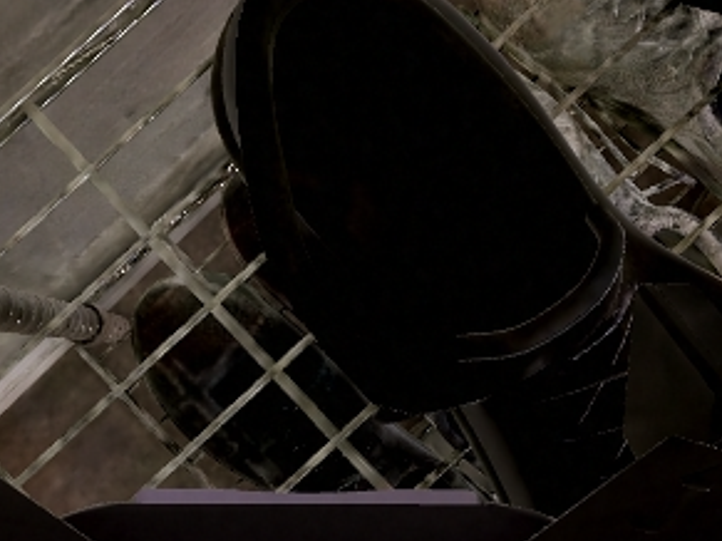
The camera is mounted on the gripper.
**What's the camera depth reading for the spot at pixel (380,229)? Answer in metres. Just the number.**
0.405

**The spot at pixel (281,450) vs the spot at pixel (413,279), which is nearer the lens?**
spot at pixel (413,279)

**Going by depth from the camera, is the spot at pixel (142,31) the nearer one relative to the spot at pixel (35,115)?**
No.

